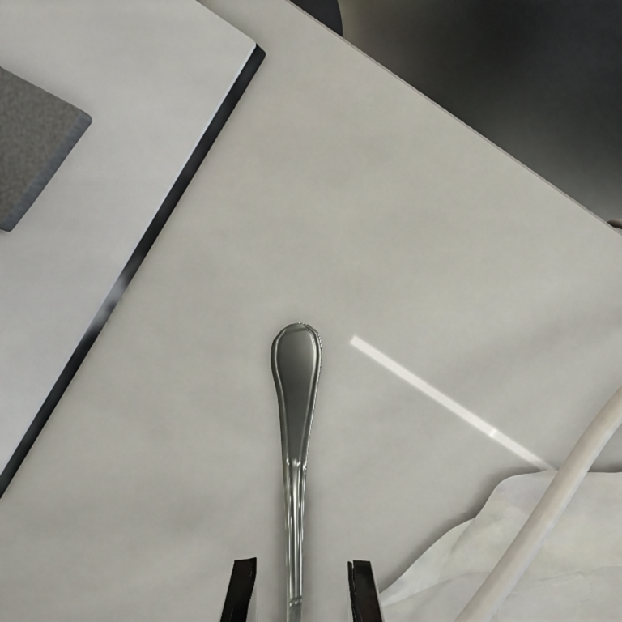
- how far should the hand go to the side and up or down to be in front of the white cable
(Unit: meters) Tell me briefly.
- Shift 0.086 m right and 0.025 m up.
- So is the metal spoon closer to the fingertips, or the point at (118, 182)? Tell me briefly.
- The metal spoon is the nearer one.
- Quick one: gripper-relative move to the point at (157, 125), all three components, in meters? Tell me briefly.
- About 0.057 m left, 0.155 m up and 0.060 m forward.
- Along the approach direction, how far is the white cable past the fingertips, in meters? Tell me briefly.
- Around 0.013 m forward.
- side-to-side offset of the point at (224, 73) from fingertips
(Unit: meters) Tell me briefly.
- Probably 0.030 m left.
